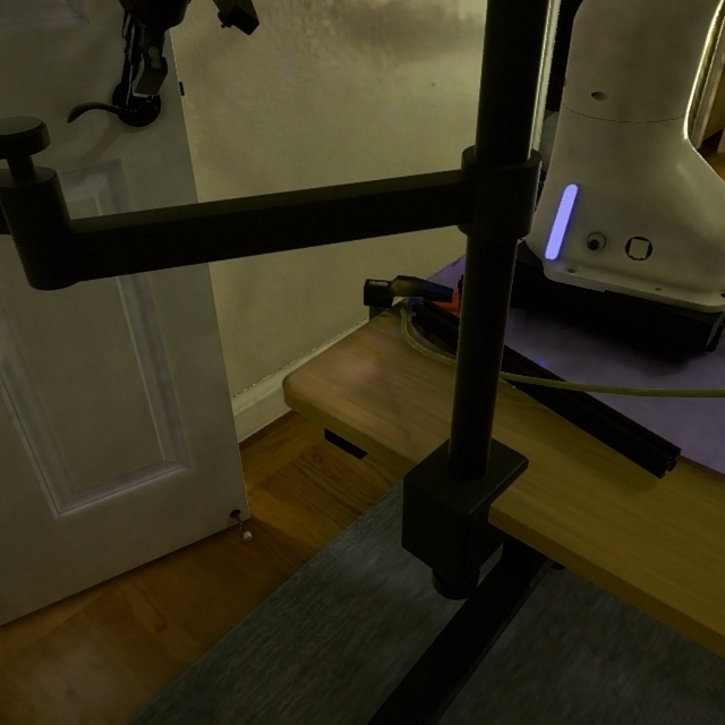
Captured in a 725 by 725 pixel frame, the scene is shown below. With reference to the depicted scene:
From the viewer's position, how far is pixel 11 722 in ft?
3.748

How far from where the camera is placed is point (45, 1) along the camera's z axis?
2.677 feet

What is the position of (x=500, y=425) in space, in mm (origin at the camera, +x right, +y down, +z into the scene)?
(111, 51, 541)

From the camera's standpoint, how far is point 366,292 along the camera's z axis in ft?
2.231

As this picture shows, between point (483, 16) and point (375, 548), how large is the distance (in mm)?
1361

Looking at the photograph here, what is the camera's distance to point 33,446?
44.12 inches

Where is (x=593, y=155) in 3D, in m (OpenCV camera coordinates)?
(0.204, -0.183, 0.592)

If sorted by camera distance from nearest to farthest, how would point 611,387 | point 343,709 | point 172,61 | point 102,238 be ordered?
point 102,238 → point 611,387 → point 172,61 → point 343,709

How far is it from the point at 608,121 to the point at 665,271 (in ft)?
0.463

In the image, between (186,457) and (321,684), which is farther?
(186,457)

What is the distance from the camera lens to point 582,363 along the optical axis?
0.598 metres

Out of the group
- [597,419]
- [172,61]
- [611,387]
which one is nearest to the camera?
[611,387]

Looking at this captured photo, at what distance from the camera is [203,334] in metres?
1.169

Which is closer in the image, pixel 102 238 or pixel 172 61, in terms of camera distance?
pixel 102 238

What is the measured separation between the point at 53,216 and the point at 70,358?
33.03 inches

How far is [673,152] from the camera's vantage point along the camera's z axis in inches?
22.88

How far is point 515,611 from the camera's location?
1183mm

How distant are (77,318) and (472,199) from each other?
2.777 ft

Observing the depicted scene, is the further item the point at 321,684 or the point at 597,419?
the point at 321,684

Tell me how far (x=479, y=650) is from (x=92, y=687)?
27.04 inches

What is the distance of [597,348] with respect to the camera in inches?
24.28

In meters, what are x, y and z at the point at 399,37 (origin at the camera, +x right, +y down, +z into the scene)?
(0.085, -0.748, 1.543)

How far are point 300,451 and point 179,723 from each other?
2.222 ft
